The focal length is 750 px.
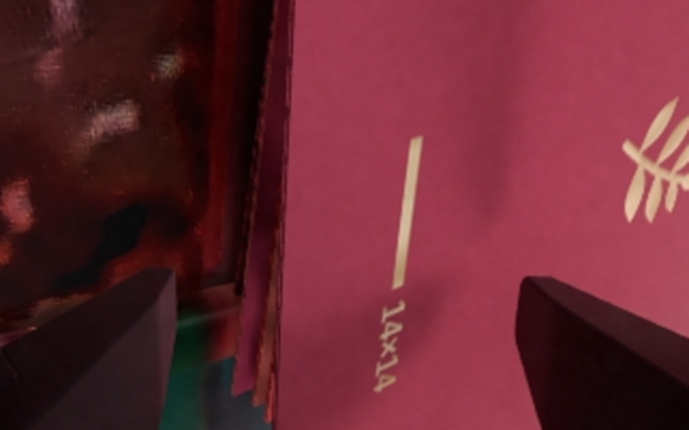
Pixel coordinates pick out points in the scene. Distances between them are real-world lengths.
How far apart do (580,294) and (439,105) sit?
0.03m

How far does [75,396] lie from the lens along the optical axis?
0.07 m

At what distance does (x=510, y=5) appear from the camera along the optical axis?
98mm

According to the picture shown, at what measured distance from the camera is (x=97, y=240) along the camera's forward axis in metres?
0.15

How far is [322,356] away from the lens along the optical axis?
0.359 ft

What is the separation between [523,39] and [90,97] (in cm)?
7.7

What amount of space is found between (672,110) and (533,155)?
0.04 meters

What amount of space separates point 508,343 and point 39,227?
9.1 cm

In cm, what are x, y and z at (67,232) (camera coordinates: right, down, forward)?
(-5.5, 0.3, 14.6)

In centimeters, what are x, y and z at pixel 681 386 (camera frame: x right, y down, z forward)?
(3.2, 1.6, 7.5)

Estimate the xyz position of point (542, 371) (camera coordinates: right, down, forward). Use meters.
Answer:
(0.026, 0.020, 0.103)

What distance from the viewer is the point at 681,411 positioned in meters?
0.07

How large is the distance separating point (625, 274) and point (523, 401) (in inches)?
1.36

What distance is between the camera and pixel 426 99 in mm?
97

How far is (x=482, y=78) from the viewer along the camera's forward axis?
10.2 centimetres

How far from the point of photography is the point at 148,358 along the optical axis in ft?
0.30

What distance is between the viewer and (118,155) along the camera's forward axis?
0.473ft

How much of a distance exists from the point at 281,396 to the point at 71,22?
0.07 m
